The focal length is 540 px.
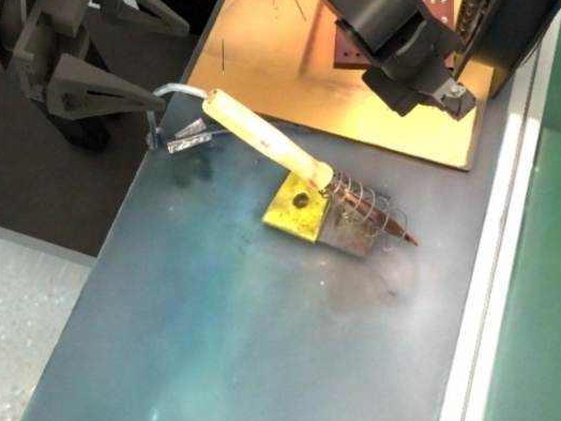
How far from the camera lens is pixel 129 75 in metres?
1.355

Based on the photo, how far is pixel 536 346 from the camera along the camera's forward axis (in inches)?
23.24

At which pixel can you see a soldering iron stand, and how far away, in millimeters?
[347, 236], 619 millimeters

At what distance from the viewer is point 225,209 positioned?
658mm

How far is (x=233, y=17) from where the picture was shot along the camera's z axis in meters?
0.745

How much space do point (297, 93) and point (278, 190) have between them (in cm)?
13.2

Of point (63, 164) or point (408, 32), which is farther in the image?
point (63, 164)

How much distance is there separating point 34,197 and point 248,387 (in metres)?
0.871

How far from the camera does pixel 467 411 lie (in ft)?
1.851

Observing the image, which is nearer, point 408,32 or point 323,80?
point 408,32

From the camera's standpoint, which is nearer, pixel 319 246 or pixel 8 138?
pixel 319 246

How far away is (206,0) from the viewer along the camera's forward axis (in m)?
1.365

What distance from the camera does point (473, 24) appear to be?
0.590m

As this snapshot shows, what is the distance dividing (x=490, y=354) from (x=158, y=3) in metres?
0.479

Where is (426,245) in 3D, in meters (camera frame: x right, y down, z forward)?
(0.172, 0.041, 0.630)

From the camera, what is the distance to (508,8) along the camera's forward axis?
0.554 m

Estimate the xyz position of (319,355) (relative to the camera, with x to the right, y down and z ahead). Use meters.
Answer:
(0.043, 0.158, 0.594)

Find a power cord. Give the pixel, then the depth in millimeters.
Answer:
[152,140], 647 millimeters

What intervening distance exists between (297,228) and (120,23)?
278mm
